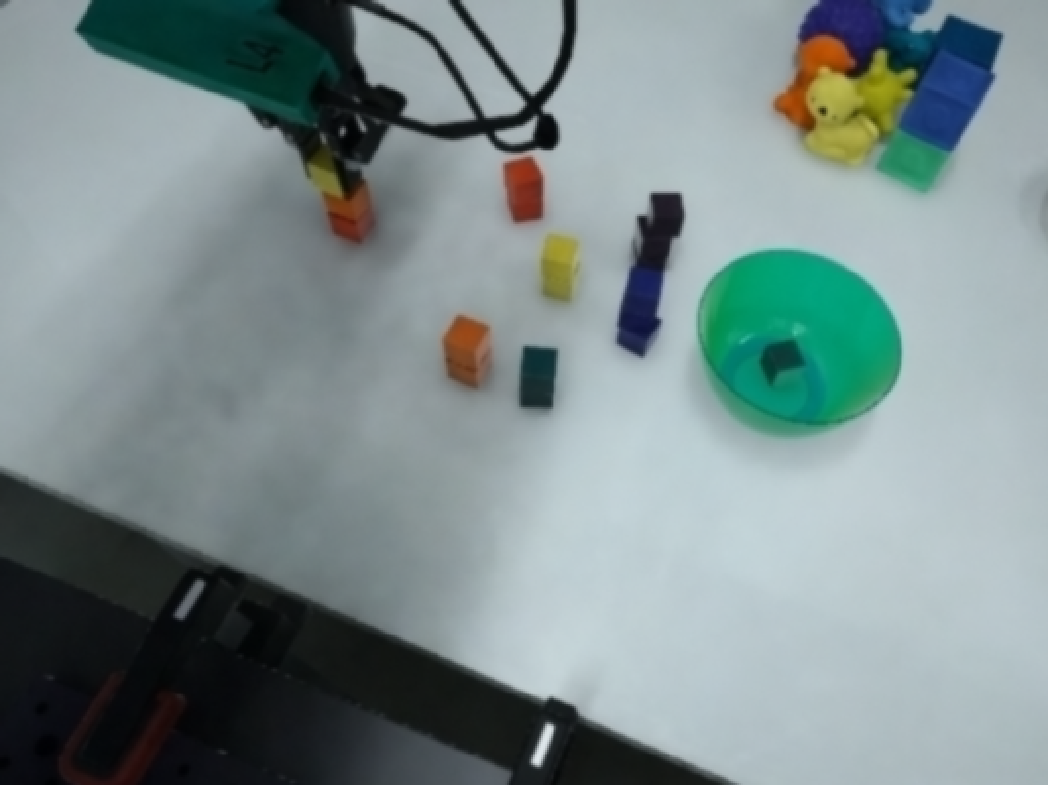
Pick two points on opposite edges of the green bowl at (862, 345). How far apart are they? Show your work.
Physical size ≈ 14.9 cm
Edge pixels: (698, 344), (900, 344)
Size in pixels = 900 - 698 = 202 px
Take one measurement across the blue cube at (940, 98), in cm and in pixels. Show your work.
Physical size ≈ 5.4 cm
Edge pixels: (918, 87), (975, 115)
Size in pixels = √((975 - 918)² + (115 - 87)²) = 64 px
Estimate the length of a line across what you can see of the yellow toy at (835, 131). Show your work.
Physical size ≈ 7.3 cm
Edge pixels: (825, 157), (854, 85)
Size in pixels = √((854 - 825)² + (157 - 85)²) = 78 px
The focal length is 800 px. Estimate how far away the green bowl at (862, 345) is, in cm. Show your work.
Distance from the camera = focal length × physical size / size in pixels = 800 × 14.9 / 202 = 59.0 cm
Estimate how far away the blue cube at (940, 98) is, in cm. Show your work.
Distance from the camera = focal length × physical size / size in pixels = 800 × 5.4 / 64 = 67.5 cm
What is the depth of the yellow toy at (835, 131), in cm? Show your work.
Distance from the camera = focal length × physical size / size in pixels = 800 × 7.3 / 78 = 74.9 cm
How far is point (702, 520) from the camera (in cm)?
58.7
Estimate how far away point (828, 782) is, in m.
0.509
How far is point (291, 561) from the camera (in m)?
0.539
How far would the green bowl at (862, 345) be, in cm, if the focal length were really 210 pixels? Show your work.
Distance from the camera = focal length × physical size / size in pixels = 210 × 14.9 / 202 = 15.5 cm
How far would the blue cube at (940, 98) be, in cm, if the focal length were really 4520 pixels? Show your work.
Distance from the camera = focal length × physical size / size in pixels = 4520 × 5.4 / 64 = 381.4 cm
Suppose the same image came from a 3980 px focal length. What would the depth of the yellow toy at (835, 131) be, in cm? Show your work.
Distance from the camera = focal length × physical size / size in pixels = 3980 × 7.3 / 78 = 372.5 cm
